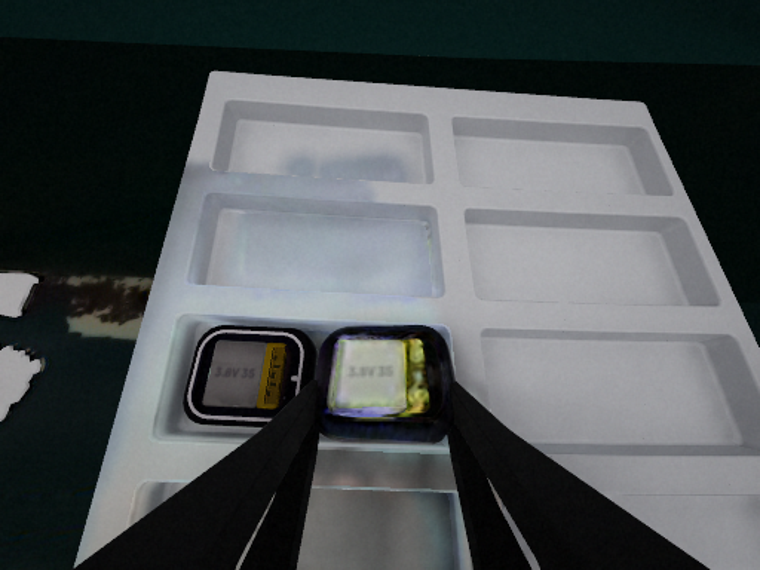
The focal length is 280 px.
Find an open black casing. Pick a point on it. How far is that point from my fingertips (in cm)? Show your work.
Where the fingertips would meet: pixel (383, 392), depth ≈ 10.6 cm
Open black casing: pixel (370, 403), depth ≈ 9.4 cm
Forward = object depth − fingertip depth = 9.4 − 10.6 = -1.2 cm
Right of the fingertips ≈ -0.4 cm
Down from the fingertips ≈ -0.1 cm
Straight-line distance = √(forward² + right² + down²) = √((-1.2)² + (-0.4)² + (-0.1)²) = 1.3 cm
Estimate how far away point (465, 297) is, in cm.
12.4
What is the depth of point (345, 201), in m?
0.141
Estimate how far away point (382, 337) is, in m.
0.110
